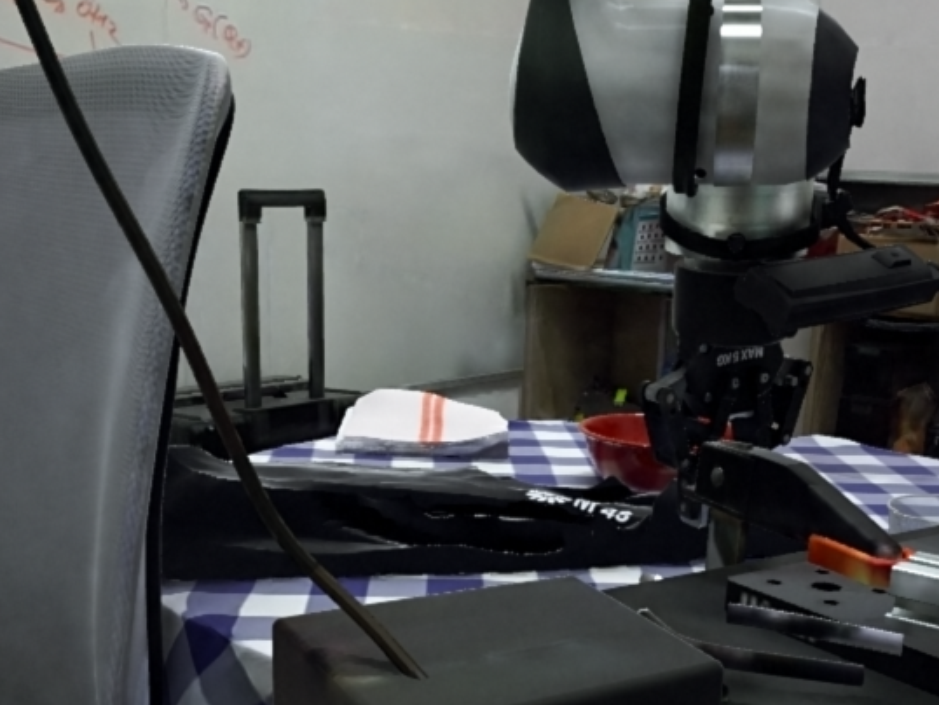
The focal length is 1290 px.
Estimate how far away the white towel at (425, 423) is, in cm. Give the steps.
Real span ~ 17.8 cm
Opposite edges: (342, 422), (507, 425)
Span in the image = sqrt((507 - 342)**2 + (425 - 422)**2) = 165 px
Distance = focal length * real span / span in the image = 1290 * 17.8 / 165 = 139.2 cm
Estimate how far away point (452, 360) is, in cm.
281.6
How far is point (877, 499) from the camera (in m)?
1.229
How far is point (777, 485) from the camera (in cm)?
49.0
